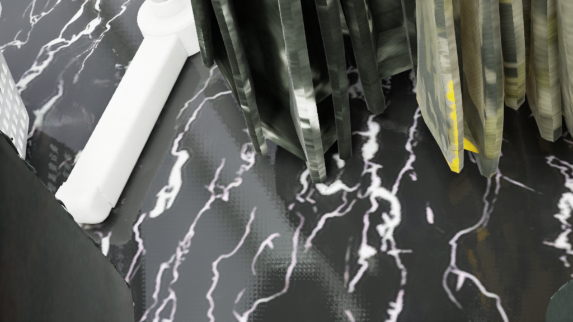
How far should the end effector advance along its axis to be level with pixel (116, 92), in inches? 15.0 in along the approach axis.
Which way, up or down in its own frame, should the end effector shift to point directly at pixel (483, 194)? It's down in the gripper's frame.
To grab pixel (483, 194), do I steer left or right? Right, I think.
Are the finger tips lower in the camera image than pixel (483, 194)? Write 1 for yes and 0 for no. 1.
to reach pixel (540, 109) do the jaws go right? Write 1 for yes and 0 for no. 1
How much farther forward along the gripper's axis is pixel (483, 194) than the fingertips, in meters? 0.258 m or so.
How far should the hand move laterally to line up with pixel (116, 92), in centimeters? Close to 12.3 cm left.
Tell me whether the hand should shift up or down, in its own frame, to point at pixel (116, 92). Go down.
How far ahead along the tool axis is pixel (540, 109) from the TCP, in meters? Looks like 0.238 m.
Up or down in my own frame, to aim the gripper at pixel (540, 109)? Move down.
